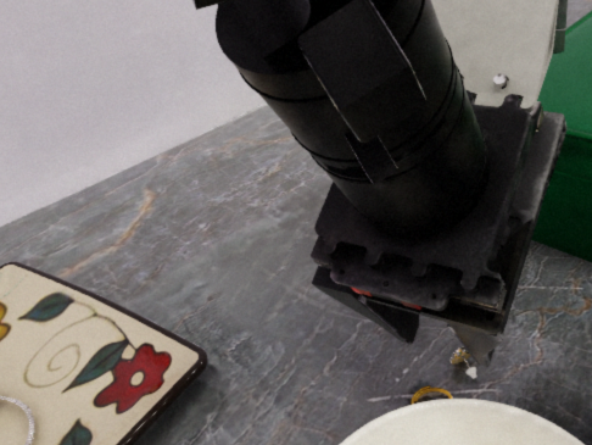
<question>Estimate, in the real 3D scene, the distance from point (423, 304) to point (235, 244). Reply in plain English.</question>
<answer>~25.4 cm</answer>
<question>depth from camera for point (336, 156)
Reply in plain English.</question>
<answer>18.7 cm.</answer>
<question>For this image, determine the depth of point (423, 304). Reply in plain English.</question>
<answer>Somewhere near 22.7 cm.</answer>
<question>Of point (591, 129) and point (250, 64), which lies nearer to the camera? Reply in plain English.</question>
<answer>Looks like point (250, 64).</answer>
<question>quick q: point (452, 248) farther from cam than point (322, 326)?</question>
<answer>No</answer>
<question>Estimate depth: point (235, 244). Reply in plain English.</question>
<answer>Maybe 46.4 cm.</answer>
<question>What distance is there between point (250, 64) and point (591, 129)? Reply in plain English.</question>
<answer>It comes to 24.0 cm.</answer>
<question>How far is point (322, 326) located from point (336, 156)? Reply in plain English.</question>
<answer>It's about 20.6 cm.</answer>
